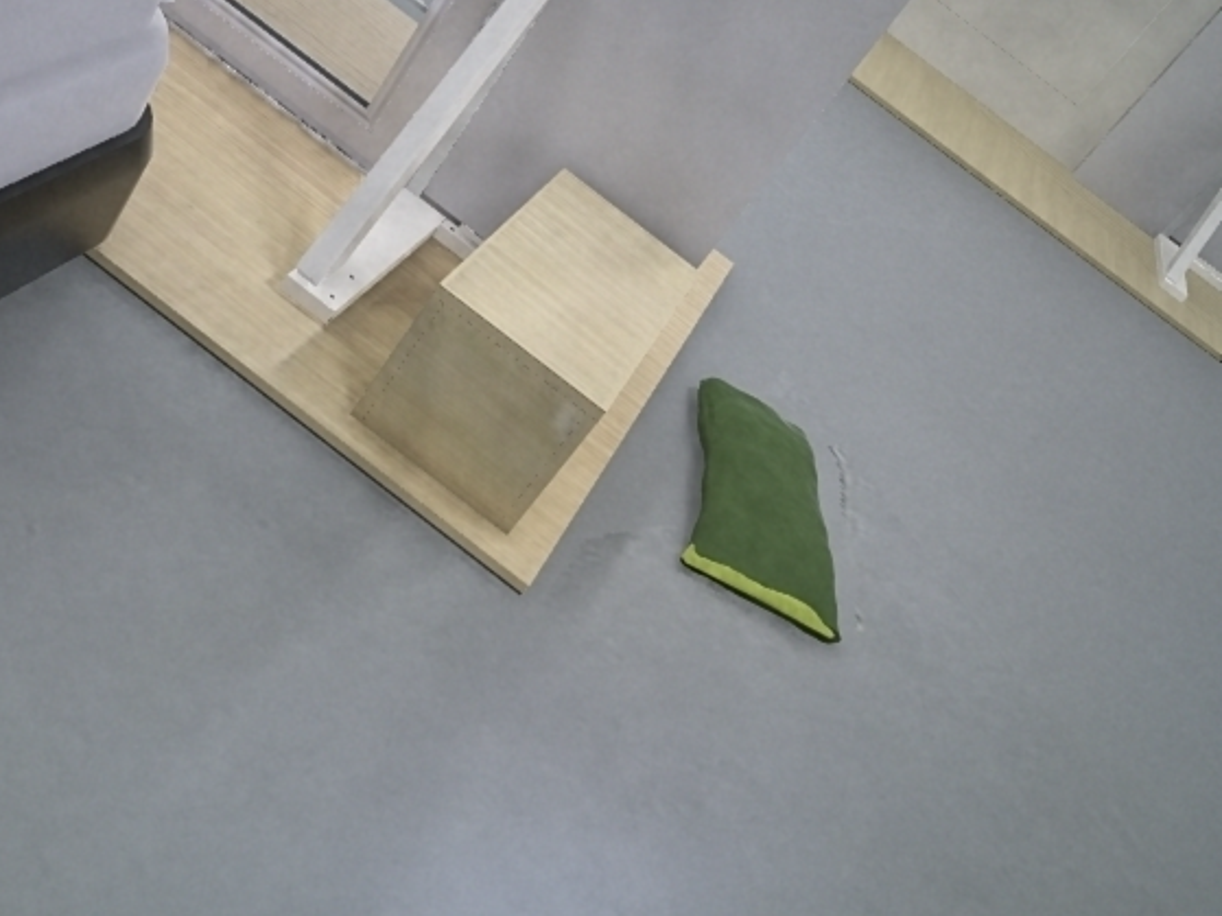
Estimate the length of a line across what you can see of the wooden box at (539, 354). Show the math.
Physical span ≈ 25.1 cm
Edge pixels: (442, 280), (609, 408)
Span in pixels = √((609 − 442)² + (408 − 280)²) = 210 px
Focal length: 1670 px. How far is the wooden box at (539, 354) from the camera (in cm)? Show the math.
Depth = focal length × physical span ÷ span in pixels = 1670 × 25.1 ÷ 210 = 199.6 cm
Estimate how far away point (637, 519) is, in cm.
232.0
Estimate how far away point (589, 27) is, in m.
2.365
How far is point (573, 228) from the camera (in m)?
2.291
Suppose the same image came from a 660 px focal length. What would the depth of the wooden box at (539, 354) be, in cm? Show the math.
Depth = focal length × physical span ÷ span in pixels = 660 × 25.1 ÷ 210 = 78.9 cm
